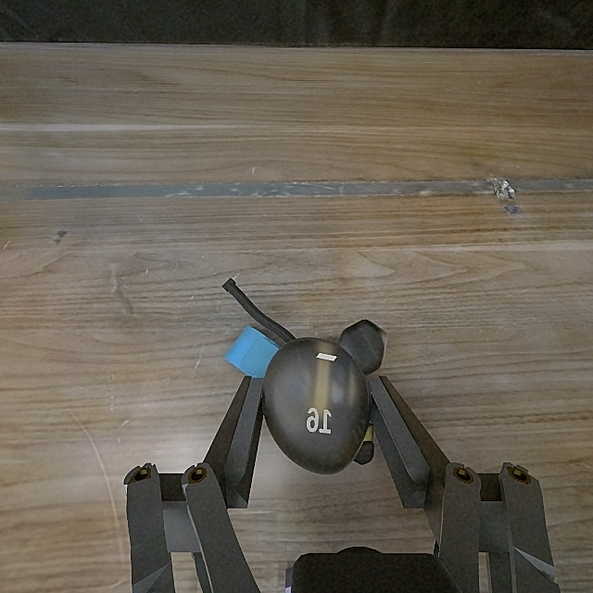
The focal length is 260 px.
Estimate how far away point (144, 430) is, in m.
0.20
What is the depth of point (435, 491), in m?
0.09
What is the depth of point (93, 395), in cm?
20.9
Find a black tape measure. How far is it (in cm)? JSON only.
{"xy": [319, 423], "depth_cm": 13.3}
